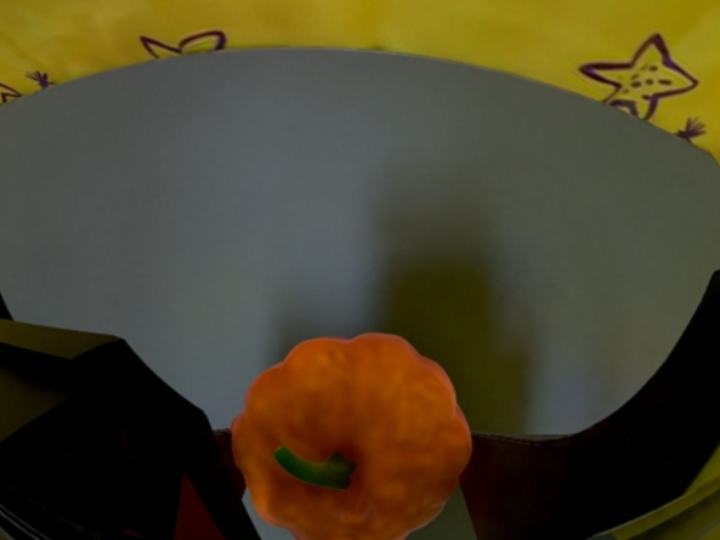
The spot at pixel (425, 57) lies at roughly 18.5 cm from the camera.
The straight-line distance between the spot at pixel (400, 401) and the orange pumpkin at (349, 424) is 1.6 cm.
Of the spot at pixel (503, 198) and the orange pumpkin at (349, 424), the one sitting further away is the spot at pixel (503, 198).
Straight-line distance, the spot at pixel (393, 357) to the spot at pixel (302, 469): 4.0 cm.
